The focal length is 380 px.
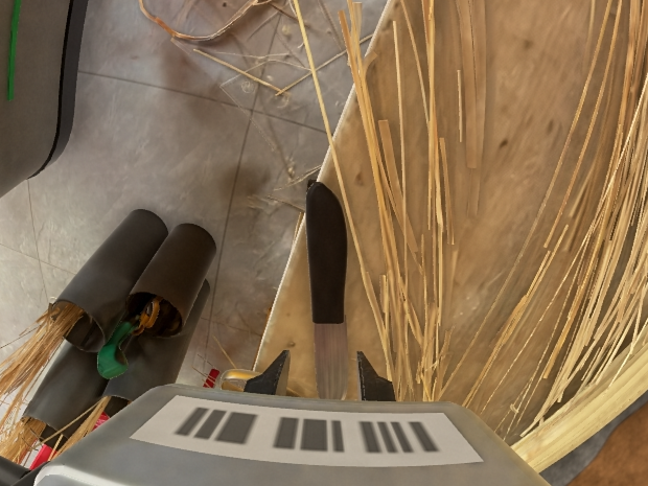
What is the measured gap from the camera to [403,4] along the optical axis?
0.151 meters

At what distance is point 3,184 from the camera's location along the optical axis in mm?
431

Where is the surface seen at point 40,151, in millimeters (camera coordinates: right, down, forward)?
(-467, -154, 487)

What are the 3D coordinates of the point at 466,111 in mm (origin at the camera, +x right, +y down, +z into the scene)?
(73, -69, 178)

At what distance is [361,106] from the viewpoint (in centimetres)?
17.9

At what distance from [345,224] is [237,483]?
186 millimetres

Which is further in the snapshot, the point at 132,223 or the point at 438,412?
the point at 132,223

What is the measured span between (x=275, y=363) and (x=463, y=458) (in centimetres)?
13.8

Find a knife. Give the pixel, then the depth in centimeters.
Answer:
(322,243), 20.8 centimeters

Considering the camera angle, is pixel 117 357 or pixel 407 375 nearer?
pixel 407 375

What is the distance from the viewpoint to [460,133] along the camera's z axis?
0.604ft

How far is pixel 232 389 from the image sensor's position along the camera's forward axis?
301 millimetres

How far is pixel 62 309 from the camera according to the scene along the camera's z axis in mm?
511

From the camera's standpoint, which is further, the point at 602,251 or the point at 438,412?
the point at 602,251

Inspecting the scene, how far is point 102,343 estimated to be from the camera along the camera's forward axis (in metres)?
0.525

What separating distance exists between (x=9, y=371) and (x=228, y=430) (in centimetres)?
61.6

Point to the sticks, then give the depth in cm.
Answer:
[56, 331], 47.6 cm

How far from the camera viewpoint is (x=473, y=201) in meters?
0.204

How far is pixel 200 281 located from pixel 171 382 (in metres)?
0.184
